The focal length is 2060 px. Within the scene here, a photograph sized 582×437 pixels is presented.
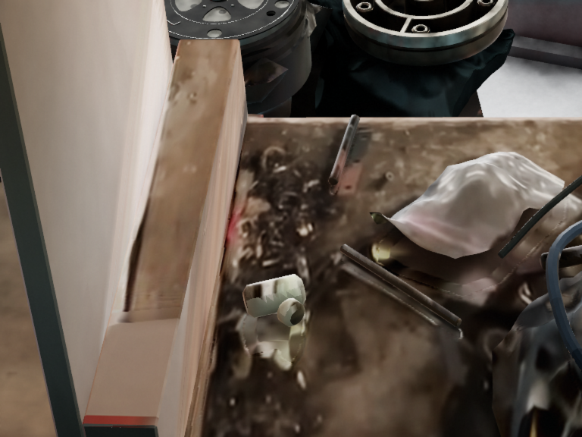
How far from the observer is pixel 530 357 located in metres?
1.036

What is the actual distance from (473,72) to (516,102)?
1.158 feet

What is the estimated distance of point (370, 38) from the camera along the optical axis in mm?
1481

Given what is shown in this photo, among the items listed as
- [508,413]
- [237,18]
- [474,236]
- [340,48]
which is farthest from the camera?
[340,48]

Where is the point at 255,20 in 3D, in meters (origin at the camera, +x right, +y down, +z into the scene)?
(-0.025, -0.138, 1.429)

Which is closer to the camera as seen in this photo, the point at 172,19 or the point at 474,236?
the point at 474,236

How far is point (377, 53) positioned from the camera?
148.6 centimetres

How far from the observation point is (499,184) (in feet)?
3.739

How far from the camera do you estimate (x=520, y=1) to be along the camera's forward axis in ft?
6.149

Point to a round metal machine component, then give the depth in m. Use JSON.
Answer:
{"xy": [270, 32], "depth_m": 1.425}

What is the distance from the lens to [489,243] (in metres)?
1.106

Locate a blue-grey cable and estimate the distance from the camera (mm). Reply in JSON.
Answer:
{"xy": [552, 267], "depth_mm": 1058}

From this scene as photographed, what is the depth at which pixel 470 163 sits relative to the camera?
1.156m

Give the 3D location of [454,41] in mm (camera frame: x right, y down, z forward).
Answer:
(116, -126, 1466)

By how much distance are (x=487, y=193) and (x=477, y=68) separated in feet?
1.255

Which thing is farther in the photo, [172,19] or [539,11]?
[539,11]

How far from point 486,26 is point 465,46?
0.81 inches

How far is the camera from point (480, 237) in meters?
1.109

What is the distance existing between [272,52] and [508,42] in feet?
0.681
